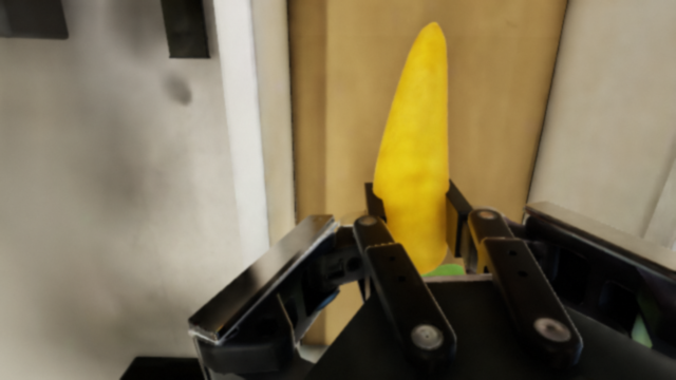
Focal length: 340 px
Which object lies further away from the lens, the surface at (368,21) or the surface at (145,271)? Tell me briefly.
That's the surface at (145,271).
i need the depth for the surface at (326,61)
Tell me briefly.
Estimated at 18.1 cm.
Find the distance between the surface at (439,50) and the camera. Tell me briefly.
Roughly 13.3 cm.
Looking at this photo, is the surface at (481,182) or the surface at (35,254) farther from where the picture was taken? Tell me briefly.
The surface at (35,254), by depth.
